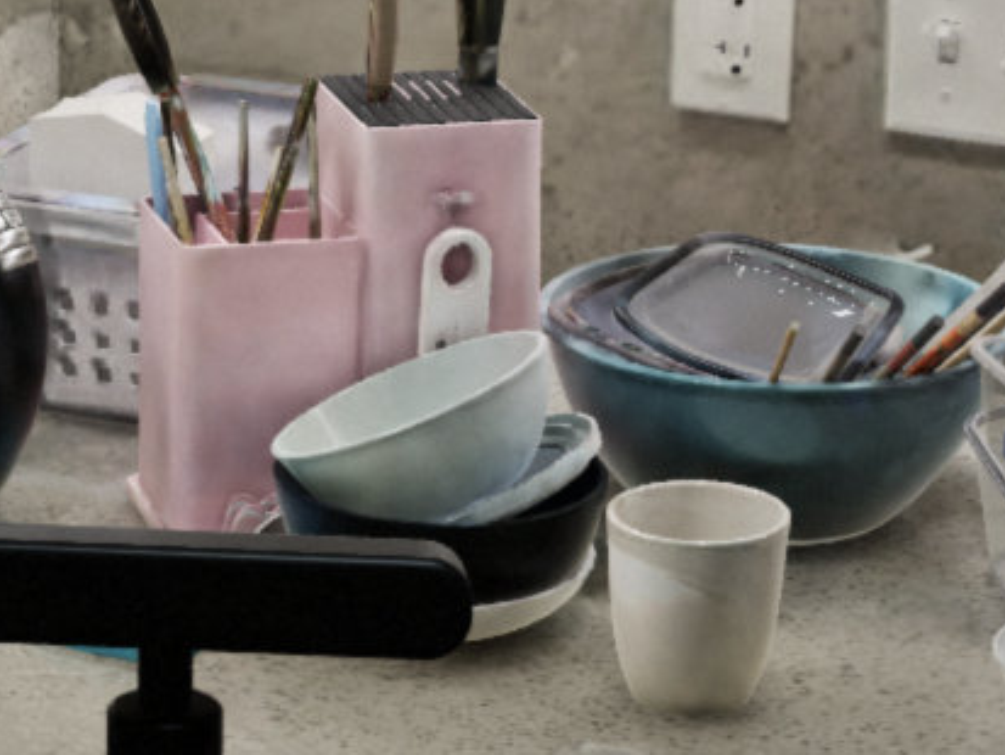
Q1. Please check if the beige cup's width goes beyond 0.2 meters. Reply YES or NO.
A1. NO

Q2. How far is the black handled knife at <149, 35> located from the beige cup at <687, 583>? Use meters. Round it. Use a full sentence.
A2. The segment joining the black handled knife at <149, 35> and the beige cup at <687, 583> has a length of 0.5 meters.

